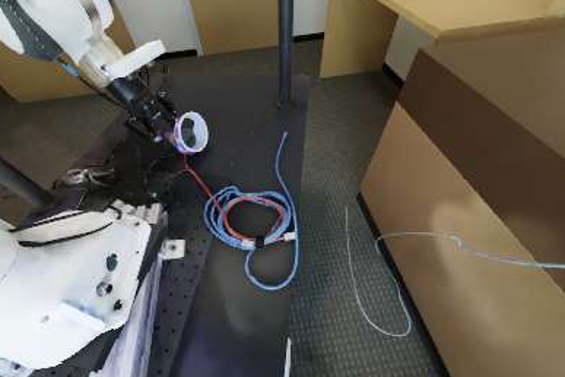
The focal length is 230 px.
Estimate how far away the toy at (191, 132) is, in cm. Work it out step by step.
Real size ≈ 9.7 cm
Opposite edges: (176, 148), (204, 120)
Size in pixels = √((204 - 176)² + (148 - 120)²) = 40 px
Distance = focal length · real size / size in pixels = 230 · 9.7 / 40 = 55.8 cm
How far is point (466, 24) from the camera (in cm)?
79.9
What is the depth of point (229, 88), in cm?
78.7
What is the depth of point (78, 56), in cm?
43.9
